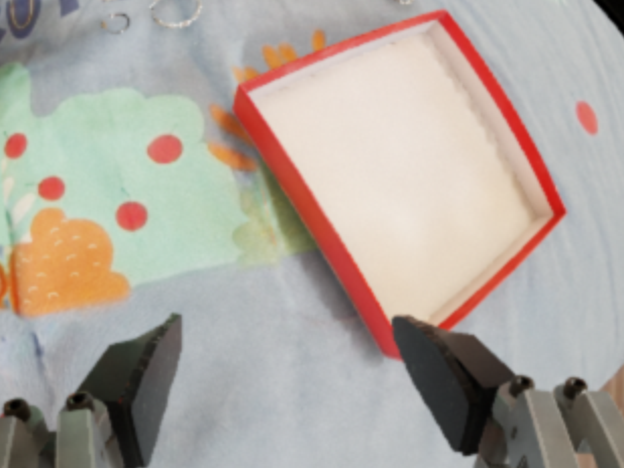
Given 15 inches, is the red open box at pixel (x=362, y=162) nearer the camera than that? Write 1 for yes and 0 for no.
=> 1
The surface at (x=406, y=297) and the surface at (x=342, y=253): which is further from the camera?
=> The surface at (x=406, y=297) sits farther back.
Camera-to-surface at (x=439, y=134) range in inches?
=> Approximately 12.2 inches.
